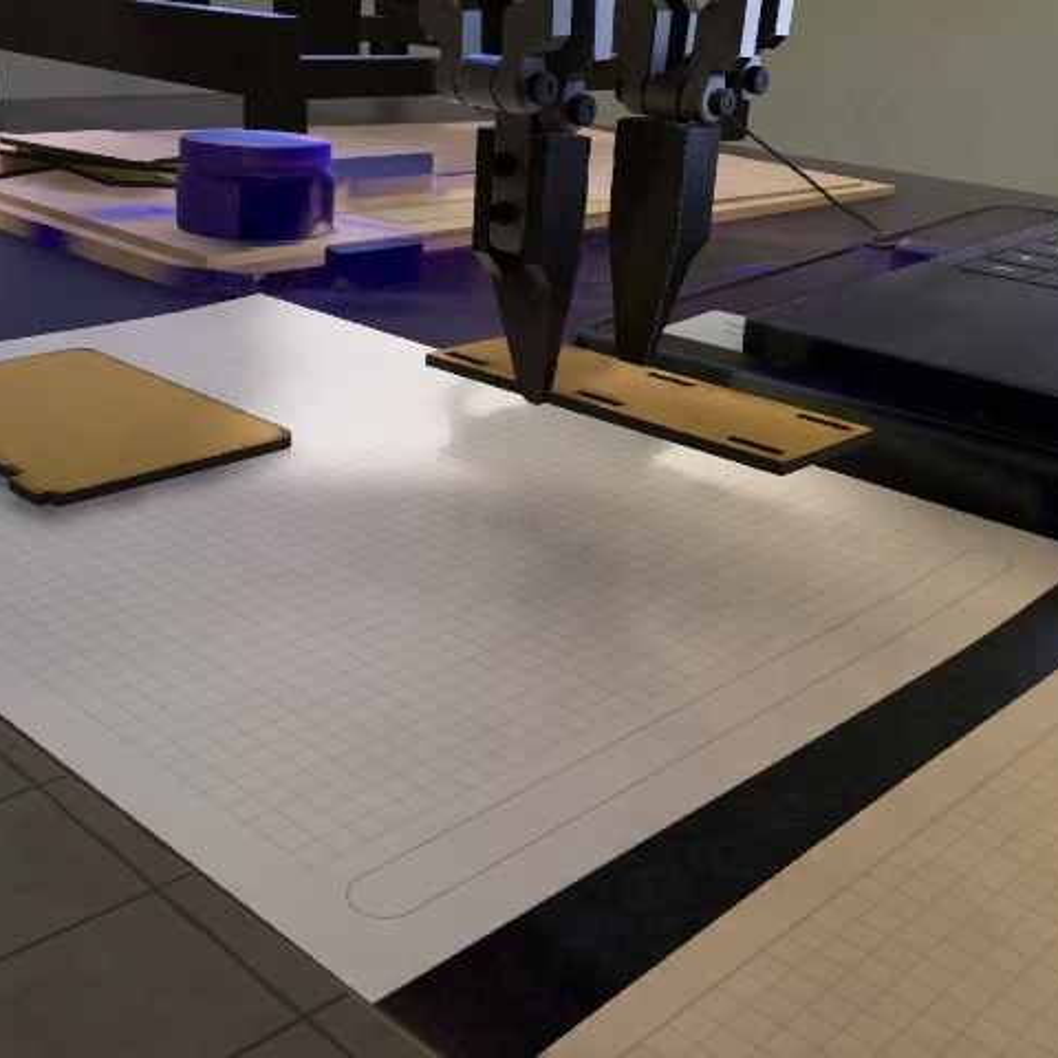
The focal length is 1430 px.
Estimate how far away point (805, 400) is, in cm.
36.7
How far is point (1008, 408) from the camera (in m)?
0.341
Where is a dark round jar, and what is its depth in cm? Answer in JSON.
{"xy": [281, 206], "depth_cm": 54.5}
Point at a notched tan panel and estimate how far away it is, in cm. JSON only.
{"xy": [100, 400], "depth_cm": 37.8}
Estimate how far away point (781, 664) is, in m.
0.264
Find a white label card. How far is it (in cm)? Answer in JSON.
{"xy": [721, 322], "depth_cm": 42.1}
